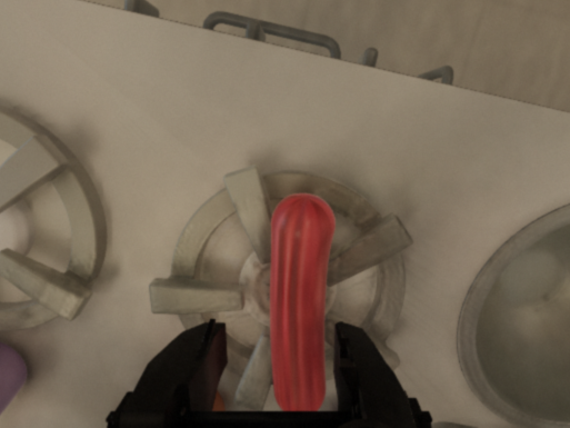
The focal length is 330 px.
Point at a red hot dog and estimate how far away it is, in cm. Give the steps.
Pixel: (298, 387)
Edge pixels: (270, 301), (325, 303)
Apparent size = √((325 - 270)² + (303 - 301)²) = 55 px
Physical size ≈ 2.6 cm
Depth = focal length × physical size / apparent size = 330 × 2.6 / 55 = 15.6 cm
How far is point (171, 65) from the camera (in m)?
0.164
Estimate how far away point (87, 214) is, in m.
0.174
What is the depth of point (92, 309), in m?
0.200
